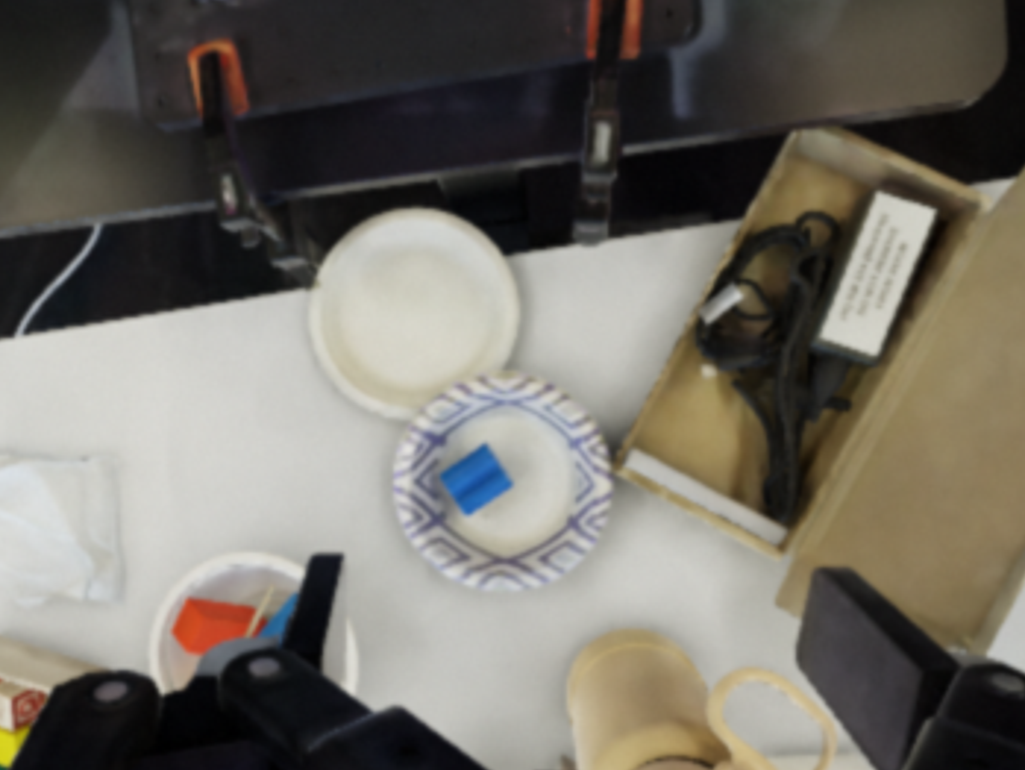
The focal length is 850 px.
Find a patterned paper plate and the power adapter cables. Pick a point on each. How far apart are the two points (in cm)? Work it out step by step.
Patterned paper plate: pixel (577, 454), depth ≈ 60.0 cm
Power adapter cables: pixel (885, 233), depth ≈ 54.6 cm
Gap in the image plane ≈ 23.5 cm
Depth gap = 60.0 − 54.6 = 5.4 cm
Straight-line distance = √(gap in the image plane² + depth gap²) = √(23.5² + 5.4²) = 24.1 cm
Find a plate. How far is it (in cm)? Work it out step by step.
Position in the image: (436, 268)
Edge pixels: (320, 358), (502, 255)
Size in pixels = √((502 − 320)² + (358 − 255)²) = 209 px
Physical size ≈ 15.0 cm
Distance = focal length × physical size ÷ size in pixels = 850 × 15.0 ÷ 209 = 61.0 cm
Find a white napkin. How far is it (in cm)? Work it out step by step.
Position in the image: (66, 509)
Edge pixels: (38, 452), (43, 601)
Size in pixels = √((43 − 38)² + (601 − 452)²) = 149 px
Physical size ≈ 12.0 cm
Distance = focal length × physical size ÷ size in pixels = 850 × 12.0 ÷ 149 = 68.5 cm
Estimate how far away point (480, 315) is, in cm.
61.5
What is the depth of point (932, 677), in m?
0.121
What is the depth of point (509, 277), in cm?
59.7
